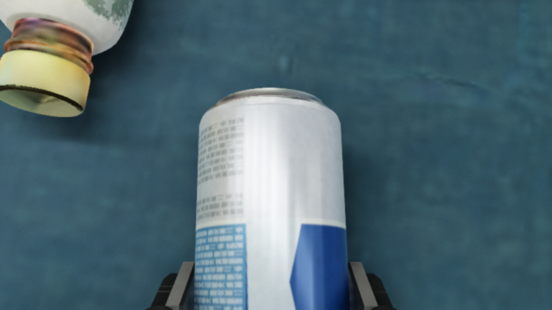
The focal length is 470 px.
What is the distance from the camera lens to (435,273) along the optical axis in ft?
0.766

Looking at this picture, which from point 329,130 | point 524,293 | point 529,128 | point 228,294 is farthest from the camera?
point 529,128

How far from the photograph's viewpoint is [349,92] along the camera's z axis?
258 millimetres

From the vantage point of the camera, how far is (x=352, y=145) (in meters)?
0.250

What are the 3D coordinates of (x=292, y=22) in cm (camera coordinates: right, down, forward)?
(0.9, -7.6, 26.9)

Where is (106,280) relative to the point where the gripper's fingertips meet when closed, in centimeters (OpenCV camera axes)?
(-8.2, 0.6, 2.4)

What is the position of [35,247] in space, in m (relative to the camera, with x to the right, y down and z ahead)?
(-0.121, 0.047, 0.235)

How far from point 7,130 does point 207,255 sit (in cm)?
14.7

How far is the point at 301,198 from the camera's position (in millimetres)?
177

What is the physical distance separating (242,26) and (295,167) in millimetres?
122

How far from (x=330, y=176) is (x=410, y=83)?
0.333 feet

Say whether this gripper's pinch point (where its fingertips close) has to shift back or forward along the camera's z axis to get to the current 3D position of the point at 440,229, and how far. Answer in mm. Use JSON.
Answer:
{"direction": "forward", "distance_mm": 31}

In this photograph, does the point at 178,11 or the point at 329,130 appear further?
the point at 178,11

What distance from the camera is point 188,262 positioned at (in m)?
0.202

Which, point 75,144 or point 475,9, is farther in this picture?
point 475,9

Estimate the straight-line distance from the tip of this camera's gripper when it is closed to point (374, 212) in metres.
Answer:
0.067

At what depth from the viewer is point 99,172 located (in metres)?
0.246

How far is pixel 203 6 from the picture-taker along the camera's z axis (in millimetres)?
271

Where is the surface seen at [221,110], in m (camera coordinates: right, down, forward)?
(-0.022, -0.018, 0.190)

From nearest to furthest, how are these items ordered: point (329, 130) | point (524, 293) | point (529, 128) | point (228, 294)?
1. point (228, 294)
2. point (329, 130)
3. point (524, 293)
4. point (529, 128)

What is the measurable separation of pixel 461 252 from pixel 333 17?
0.146 meters

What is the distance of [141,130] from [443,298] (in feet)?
0.581

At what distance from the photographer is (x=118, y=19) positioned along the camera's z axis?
23.0 cm

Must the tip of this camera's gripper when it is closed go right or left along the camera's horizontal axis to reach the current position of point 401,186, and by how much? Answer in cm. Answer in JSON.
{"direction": "right", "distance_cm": 6.7}

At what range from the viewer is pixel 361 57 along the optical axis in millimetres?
263

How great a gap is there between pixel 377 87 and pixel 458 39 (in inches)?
2.21

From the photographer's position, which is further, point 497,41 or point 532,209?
point 497,41
